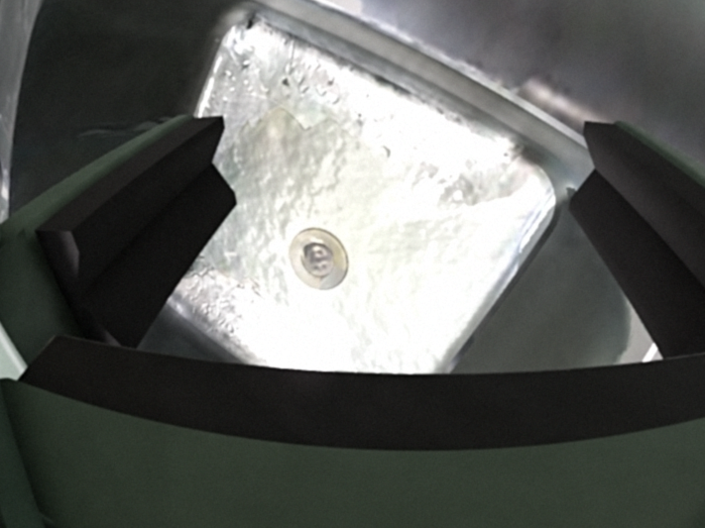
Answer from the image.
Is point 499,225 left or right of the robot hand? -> right
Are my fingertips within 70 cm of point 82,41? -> yes
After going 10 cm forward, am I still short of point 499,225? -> yes
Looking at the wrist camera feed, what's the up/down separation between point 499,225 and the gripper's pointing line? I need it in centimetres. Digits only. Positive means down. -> +18.8
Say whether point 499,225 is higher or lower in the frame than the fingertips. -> lower
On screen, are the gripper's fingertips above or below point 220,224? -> above
